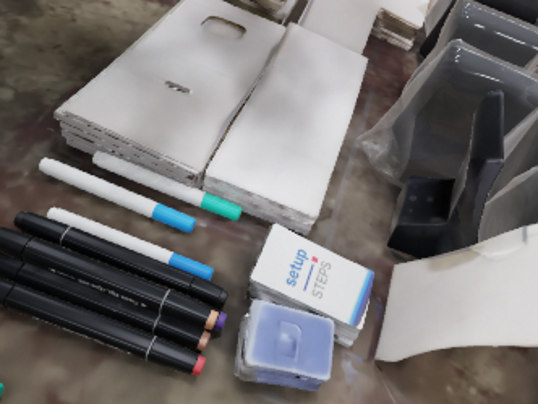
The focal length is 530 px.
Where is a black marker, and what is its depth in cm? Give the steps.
Position in the image: (143, 292)
Endpoints: (24, 247), (163, 301)
Apparent span = √((163 − 24)² + (301 − 247)²) = 149 px
Real span ≈ 9.4 cm
Depth = focal length × real span / apparent span = 530 × 9.4 / 149 = 33.4 cm
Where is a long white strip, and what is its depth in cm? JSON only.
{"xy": [503, 286], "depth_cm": 35.4}
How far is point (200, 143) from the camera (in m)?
0.430
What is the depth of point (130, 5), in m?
0.567
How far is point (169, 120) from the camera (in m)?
0.433
